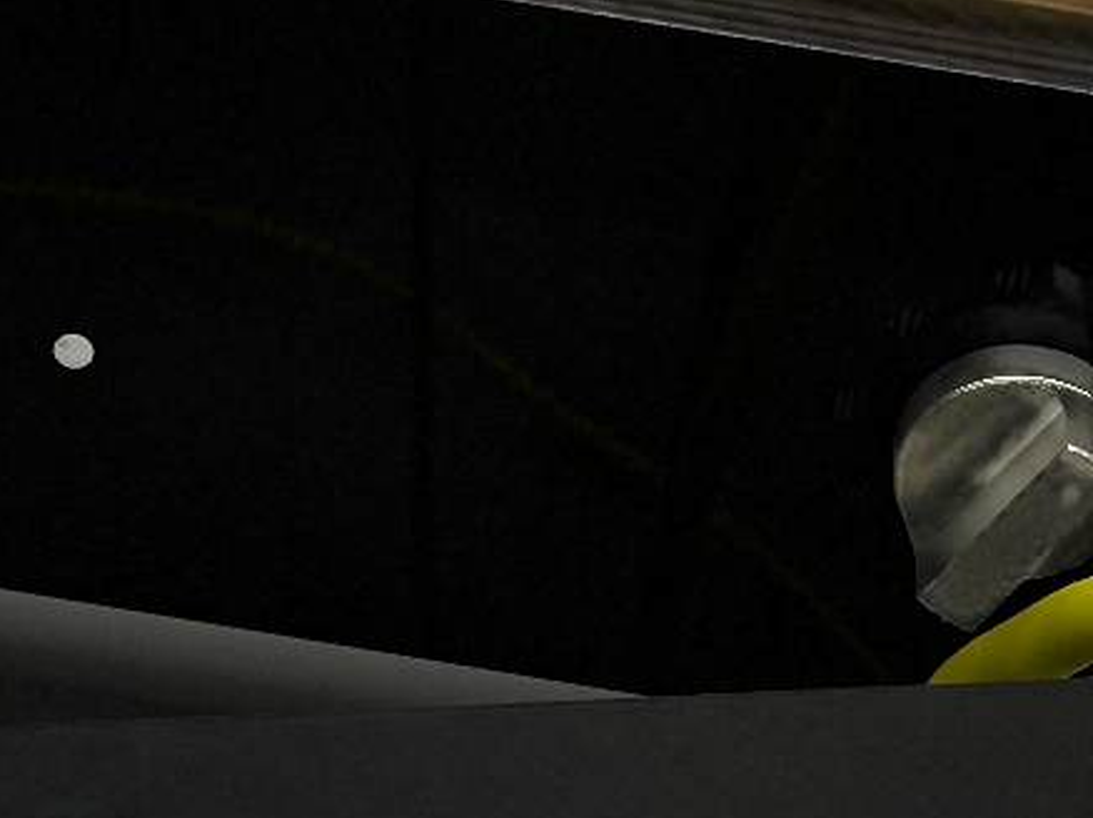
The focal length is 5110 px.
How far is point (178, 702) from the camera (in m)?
0.840
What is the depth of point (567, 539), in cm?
81.6
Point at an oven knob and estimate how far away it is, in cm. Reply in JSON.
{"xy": [1014, 502], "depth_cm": 77.1}
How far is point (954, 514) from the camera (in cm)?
78.6
